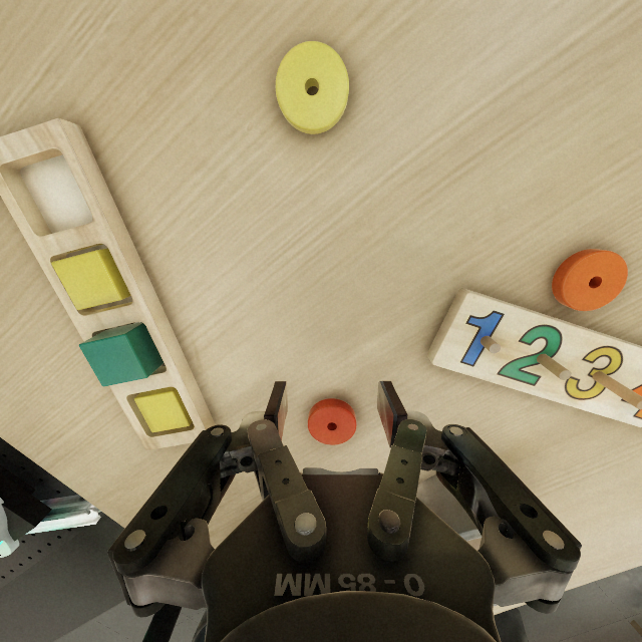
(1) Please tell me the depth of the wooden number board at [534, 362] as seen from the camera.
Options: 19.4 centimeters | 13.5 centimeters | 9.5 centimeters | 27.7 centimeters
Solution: 19.4 centimeters
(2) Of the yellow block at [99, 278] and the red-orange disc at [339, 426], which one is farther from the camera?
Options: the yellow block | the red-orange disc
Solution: the red-orange disc
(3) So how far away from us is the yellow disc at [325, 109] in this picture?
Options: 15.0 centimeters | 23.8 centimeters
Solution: 15.0 centimeters
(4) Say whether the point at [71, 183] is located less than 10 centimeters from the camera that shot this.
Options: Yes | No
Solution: No
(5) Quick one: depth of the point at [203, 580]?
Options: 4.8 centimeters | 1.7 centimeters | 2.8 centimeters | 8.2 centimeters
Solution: 8.2 centimeters
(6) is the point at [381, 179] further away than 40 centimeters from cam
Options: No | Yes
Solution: No
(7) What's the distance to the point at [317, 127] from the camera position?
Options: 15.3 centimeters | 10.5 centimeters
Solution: 15.3 centimeters
